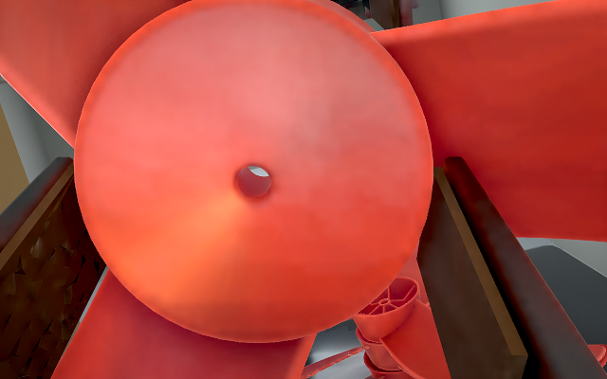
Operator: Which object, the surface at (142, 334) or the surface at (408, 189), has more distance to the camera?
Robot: Probably the surface at (142, 334).
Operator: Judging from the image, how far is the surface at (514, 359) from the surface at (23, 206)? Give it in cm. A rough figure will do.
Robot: roughly 8 cm
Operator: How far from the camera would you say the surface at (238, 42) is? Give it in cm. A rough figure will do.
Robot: I'd estimate 8 cm.
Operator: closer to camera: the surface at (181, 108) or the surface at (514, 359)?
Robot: It's the surface at (514, 359).
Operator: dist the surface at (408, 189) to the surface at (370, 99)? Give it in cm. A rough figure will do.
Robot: About 2 cm apart.
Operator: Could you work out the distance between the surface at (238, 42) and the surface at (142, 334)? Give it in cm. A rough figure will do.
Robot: I get 7 cm.
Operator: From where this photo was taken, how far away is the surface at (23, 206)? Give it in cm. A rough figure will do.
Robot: I'd estimate 9 cm.
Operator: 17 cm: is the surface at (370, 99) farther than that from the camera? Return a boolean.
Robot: false
